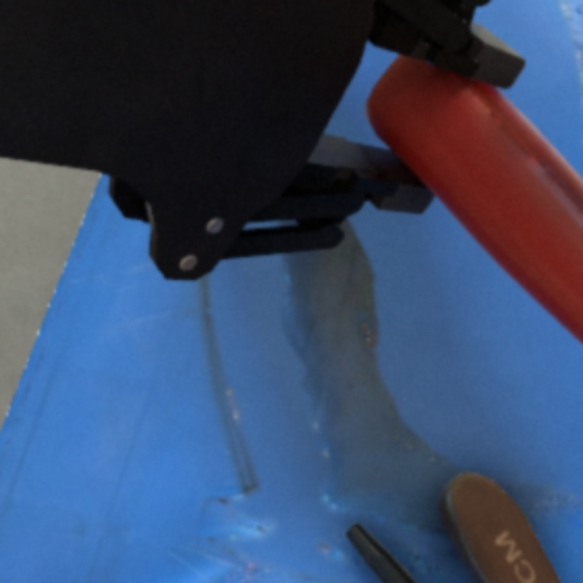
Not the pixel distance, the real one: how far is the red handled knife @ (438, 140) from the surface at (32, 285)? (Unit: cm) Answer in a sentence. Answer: In the real scene, the red handled knife @ (438, 140) and the surface at (32, 285) are separated by 49.0 cm, point to point.
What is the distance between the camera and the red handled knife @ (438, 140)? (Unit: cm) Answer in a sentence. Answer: In camera coordinates, the red handled knife @ (438, 140) has a depth of 21.0 cm.
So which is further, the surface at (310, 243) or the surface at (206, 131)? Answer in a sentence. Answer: Given the surface at (310, 243) and the surface at (206, 131), the farther one from the lens is the surface at (310, 243).
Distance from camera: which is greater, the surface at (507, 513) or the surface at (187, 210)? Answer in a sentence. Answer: As for the surface at (507, 513) and the surface at (187, 210), the farther away is the surface at (507, 513).
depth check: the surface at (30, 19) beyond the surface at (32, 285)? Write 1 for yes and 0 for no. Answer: 0
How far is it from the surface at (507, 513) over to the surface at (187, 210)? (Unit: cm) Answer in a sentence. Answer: The distance of the surface at (507, 513) from the surface at (187, 210) is about 18.8 cm.
